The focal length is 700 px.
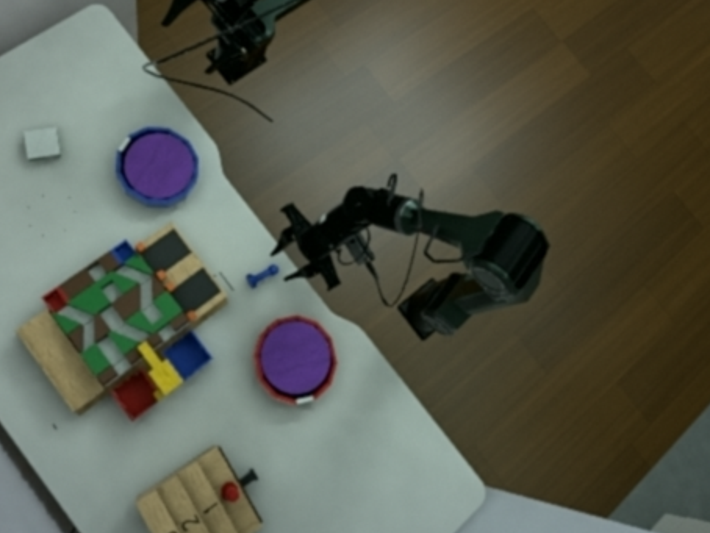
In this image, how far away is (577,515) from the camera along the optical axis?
1131mm

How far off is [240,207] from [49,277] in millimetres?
369

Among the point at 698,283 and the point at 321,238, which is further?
the point at 698,283

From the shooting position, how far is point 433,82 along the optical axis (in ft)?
7.69

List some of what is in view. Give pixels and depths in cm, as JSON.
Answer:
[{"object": "blue round container", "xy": [166, 202], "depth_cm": 125.1}, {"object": "wooden stepped box", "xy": [185, 516], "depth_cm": 114.3}, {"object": "red round container", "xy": [260, 339], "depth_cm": 125.7}, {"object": "maze", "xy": [133, 382], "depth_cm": 121.5}]

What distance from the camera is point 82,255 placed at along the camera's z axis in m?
1.23

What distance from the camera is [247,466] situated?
4.112ft

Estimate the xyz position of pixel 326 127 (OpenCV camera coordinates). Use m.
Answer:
(-0.093, -0.445, 2.208)

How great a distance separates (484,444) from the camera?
85.32 inches

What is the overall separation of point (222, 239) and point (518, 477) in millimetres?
1307

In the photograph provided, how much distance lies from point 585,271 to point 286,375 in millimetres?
1415

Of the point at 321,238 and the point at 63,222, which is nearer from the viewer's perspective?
the point at 321,238

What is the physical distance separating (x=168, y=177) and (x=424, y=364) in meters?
1.15

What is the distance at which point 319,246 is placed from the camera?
1.16 meters

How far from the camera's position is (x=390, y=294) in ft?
7.11

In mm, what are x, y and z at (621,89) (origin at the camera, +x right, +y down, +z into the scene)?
(942, -632, 2542)

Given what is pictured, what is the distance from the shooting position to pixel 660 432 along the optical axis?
233.3cm
